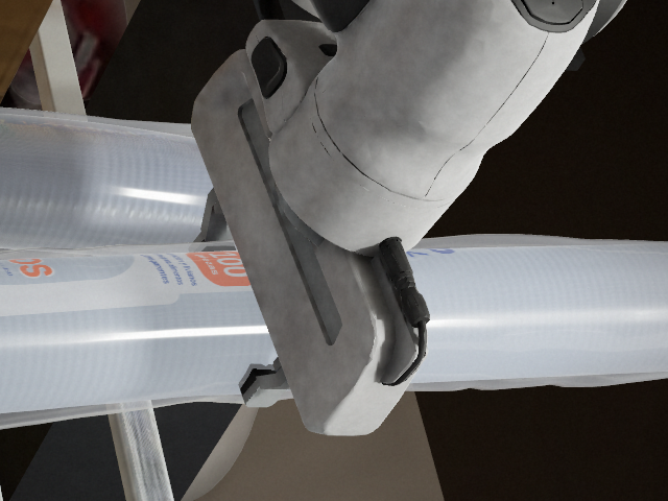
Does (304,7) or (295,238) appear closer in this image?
(295,238)

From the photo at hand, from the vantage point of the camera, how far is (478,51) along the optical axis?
1337mm

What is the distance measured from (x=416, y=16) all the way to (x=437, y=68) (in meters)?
0.025

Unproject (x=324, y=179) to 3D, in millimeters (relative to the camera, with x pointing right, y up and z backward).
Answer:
(-5, 33, -1406)

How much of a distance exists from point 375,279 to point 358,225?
0.029 m

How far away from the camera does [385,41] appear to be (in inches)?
53.70

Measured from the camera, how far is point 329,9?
54.97 inches

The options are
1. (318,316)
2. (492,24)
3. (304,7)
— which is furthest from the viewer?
(304,7)

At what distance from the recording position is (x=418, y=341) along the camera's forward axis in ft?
4.613

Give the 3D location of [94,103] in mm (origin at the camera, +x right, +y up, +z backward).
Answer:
(-161, 99, -2035)

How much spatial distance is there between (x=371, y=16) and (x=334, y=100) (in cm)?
4.5

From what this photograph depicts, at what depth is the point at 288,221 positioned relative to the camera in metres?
1.469

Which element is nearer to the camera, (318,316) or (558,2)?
(558,2)

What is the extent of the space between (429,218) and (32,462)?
780 millimetres

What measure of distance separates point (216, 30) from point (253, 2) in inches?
2.09

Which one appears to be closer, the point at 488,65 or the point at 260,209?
the point at 488,65

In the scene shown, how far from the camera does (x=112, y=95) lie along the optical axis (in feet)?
6.589

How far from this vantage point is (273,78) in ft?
4.760

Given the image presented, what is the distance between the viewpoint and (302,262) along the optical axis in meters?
1.458

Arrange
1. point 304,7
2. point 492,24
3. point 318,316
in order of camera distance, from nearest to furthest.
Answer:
point 492,24 < point 318,316 < point 304,7

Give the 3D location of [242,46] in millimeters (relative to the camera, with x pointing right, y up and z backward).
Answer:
(-55, 124, -1832)

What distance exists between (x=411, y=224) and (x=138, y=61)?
0.585m

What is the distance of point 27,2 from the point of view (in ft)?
5.093
